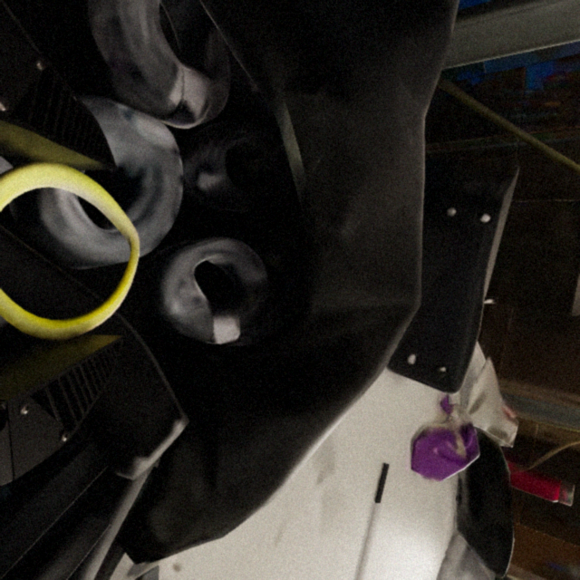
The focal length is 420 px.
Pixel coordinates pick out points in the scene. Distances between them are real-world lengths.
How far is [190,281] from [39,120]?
19.6cm

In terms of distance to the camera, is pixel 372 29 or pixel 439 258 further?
pixel 439 258

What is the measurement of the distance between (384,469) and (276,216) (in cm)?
49.1

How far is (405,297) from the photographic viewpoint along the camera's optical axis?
33.8cm

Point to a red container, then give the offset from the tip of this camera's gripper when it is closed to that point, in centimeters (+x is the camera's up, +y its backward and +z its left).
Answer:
(532, 484), offset (-53.3, -93.8, -72.5)

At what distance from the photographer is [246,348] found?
0.289 metres

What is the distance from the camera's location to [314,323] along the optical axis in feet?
0.977

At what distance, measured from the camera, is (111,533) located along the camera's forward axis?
0.889 ft

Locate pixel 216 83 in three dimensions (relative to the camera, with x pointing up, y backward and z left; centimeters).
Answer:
(13.1, -26.5, 4.7)

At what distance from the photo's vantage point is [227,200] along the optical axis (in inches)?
13.33

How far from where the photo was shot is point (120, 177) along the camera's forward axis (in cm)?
26.3

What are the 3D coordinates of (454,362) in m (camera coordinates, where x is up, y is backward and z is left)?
(-0.105, -0.610, -0.240)

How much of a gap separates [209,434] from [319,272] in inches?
5.26

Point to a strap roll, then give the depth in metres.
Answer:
(220, 323), 0.324 metres

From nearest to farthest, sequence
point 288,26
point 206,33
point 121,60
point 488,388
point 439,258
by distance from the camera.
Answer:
point 288,26 → point 121,60 → point 206,33 → point 439,258 → point 488,388

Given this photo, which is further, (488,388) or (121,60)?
(488,388)

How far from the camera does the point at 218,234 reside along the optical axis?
37.2 cm

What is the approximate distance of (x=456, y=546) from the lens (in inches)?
39.90

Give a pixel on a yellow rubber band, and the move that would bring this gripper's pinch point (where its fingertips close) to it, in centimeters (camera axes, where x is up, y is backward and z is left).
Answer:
[75,180], offset (2.6, 1.9, 0.1)

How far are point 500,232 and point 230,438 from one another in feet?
1.837
